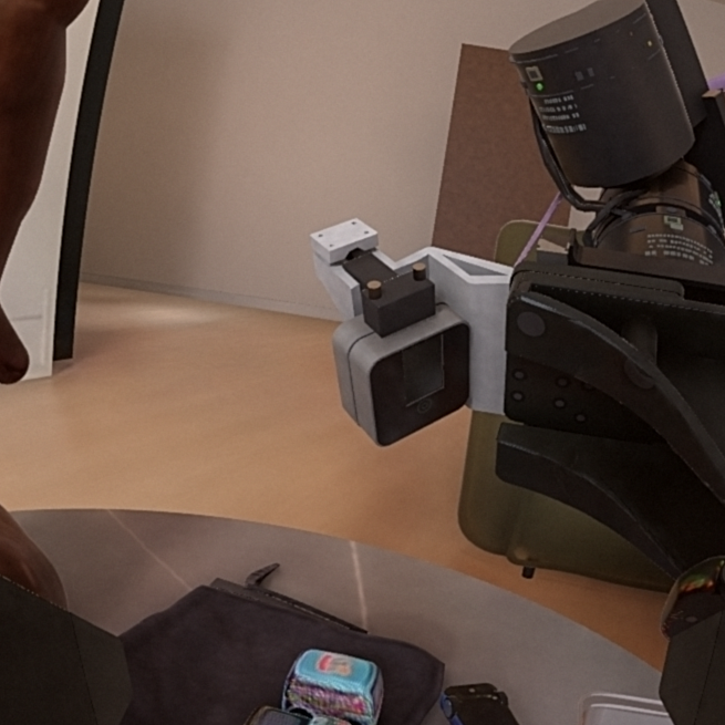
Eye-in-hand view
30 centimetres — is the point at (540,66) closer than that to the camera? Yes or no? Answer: yes
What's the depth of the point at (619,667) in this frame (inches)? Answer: 14.2 inches
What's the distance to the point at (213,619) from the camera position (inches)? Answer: 13.7 inches
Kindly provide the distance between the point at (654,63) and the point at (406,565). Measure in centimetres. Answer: 36.9 centimetres
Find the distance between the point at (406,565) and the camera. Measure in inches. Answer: 18.6 inches
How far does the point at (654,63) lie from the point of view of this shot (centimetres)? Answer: 21.2 centimetres
